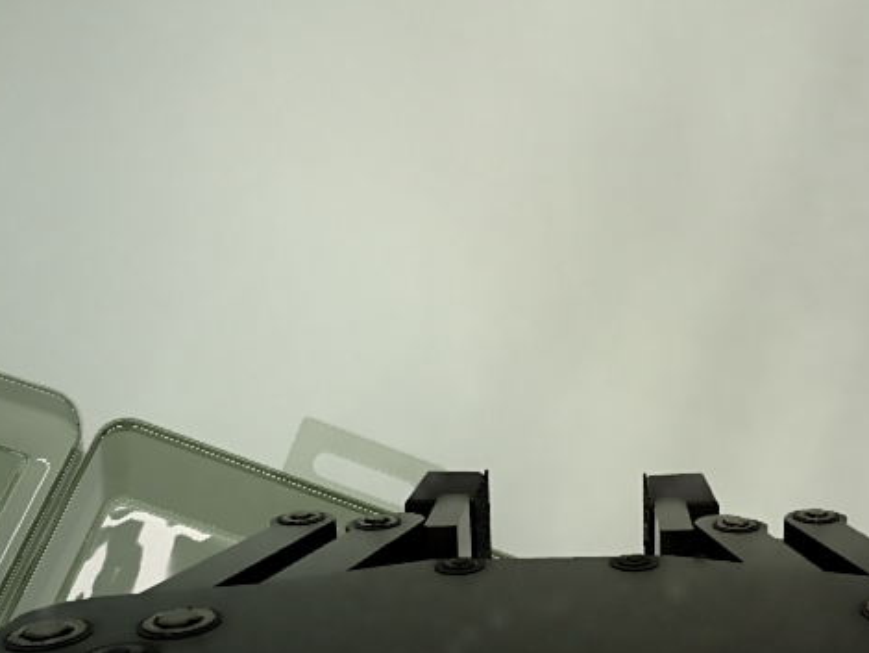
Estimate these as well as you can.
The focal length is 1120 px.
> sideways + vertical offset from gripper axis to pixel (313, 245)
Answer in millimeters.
79 to the left / 33 up
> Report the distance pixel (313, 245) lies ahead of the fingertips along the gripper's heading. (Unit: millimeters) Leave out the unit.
173
